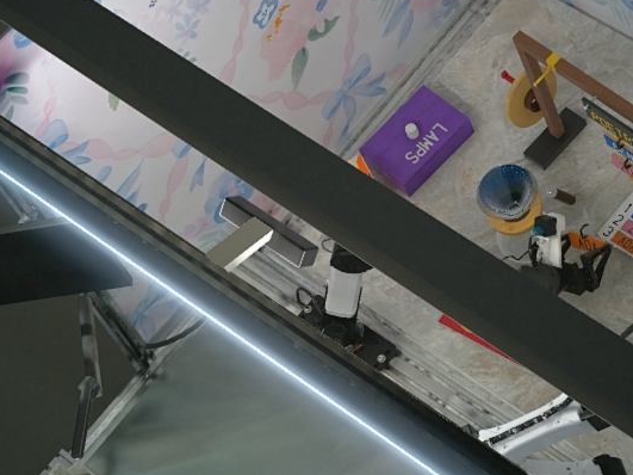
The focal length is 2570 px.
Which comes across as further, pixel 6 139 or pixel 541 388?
pixel 541 388

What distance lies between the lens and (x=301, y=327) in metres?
3.55

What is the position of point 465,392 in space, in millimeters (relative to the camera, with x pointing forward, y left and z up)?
(4532, -263, -272)

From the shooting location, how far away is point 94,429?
4.71m

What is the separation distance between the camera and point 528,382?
4.51 m

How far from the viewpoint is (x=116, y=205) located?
12.290ft

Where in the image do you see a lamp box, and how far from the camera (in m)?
(421, 177), 4.747 m

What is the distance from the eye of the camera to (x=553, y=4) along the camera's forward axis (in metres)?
4.88

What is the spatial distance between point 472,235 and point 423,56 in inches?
17.64

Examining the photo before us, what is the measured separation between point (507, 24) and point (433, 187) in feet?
1.21

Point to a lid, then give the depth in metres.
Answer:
[427, 124], 4.768 metres

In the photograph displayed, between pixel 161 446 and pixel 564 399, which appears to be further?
pixel 161 446

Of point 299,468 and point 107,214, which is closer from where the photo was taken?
point 107,214

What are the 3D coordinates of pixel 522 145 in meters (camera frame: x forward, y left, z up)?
(4.745, -0.381, 0.171)

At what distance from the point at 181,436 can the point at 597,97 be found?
38.66 inches

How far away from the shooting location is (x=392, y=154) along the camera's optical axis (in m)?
4.76

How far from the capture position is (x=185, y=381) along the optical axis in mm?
4704

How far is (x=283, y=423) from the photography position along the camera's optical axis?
15.106ft

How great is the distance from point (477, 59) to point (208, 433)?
883mm

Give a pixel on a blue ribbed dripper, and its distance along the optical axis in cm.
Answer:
(507, 187), 453.1 cm
